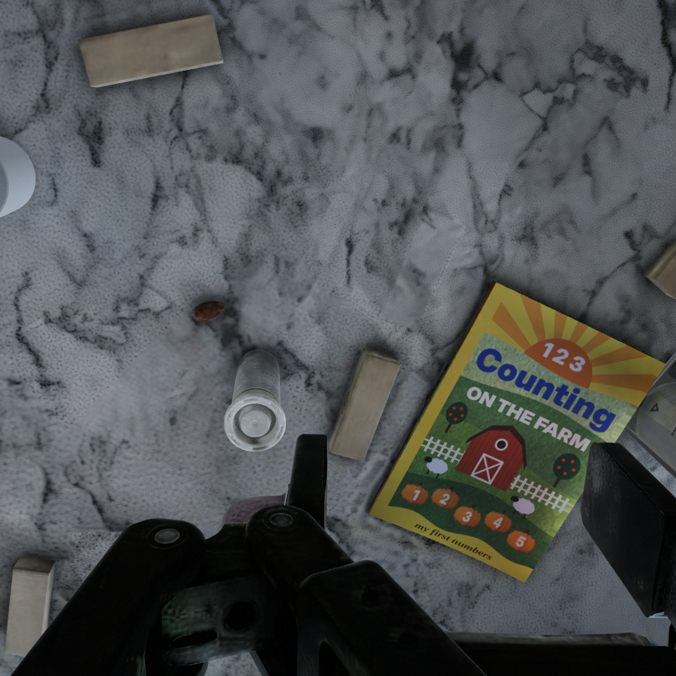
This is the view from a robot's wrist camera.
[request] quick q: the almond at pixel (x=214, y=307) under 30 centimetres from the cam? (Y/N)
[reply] N
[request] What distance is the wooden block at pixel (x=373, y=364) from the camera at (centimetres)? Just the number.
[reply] 44.8
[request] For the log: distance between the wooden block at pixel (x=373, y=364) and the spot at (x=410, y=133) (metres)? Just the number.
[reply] 0.148
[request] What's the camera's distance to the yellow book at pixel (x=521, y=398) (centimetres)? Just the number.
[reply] 47.1
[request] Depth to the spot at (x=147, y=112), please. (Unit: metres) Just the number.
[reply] 0.401
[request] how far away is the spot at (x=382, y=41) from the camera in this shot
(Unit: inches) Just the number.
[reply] 15.7
